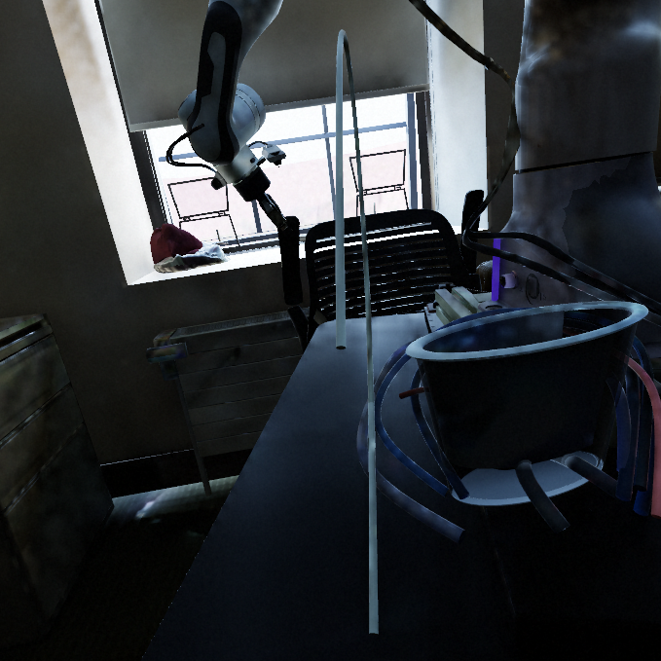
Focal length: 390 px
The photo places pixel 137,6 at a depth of 134 centimeters.
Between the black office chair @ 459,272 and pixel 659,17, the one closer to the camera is pixel 659,17.
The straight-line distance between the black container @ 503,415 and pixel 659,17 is 37 centimeters.
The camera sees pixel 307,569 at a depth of 22 centimeters.
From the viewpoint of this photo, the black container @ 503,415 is 20 centimeters away.
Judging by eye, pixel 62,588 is 105 centimeters from the camera.
